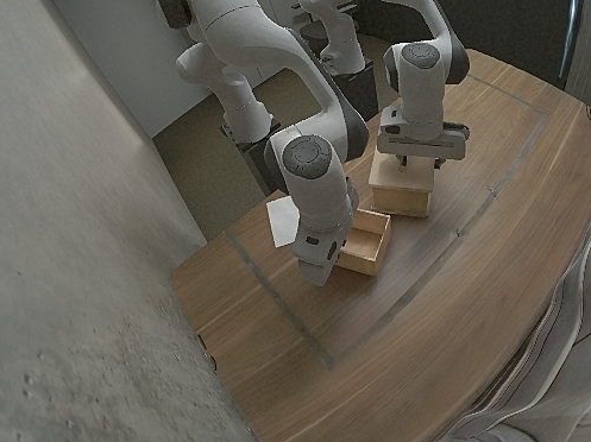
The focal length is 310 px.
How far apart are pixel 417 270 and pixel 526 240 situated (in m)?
0.293

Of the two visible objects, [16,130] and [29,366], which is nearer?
[29,366]

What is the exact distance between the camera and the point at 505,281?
568 mm

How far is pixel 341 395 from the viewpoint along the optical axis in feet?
1.813

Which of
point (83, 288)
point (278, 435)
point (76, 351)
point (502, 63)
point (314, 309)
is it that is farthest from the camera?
point (502, 63)

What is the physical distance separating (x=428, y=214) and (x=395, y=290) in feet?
0.686

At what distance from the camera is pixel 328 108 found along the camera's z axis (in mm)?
476

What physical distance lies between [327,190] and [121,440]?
0.417 m

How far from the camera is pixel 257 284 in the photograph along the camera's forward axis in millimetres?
745

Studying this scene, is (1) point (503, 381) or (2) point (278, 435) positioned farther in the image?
(2) point (278, 435)

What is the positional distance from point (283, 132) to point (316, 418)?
55.8 centimetres

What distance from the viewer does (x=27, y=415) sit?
0.162 meters

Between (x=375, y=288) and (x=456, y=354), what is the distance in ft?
0.776

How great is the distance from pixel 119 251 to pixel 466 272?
79.6 cm

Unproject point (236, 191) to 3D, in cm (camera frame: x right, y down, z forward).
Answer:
(-43.0, -20.9, 217.2)

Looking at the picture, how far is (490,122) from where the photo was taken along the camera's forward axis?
2.642ft

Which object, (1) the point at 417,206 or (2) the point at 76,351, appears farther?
(1) the point at 417,206

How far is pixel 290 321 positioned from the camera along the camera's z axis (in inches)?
26.43

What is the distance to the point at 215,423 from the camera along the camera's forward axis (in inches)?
18.52

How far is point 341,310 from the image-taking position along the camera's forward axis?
0.653 m

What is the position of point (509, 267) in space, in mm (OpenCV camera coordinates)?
(492, 115, 579)

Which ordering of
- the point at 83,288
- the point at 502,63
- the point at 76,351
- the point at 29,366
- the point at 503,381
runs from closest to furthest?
the point at 29,366
the point at 76,351
the point at 83,288
the point at 503,381
the point at 502,63

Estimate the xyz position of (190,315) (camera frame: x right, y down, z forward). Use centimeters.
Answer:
(-27.1, 25.1, 74.4)
